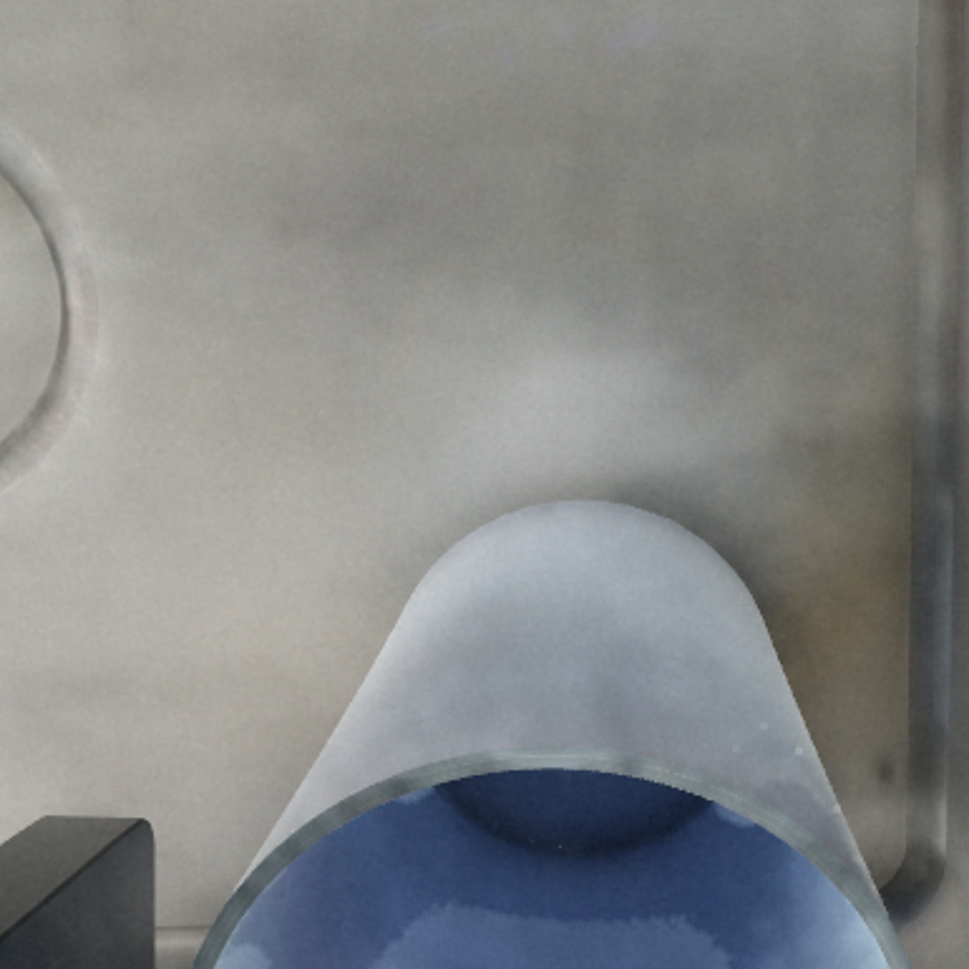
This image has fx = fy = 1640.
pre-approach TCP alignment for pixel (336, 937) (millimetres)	left by 20 and down by 7
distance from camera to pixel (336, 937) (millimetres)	134
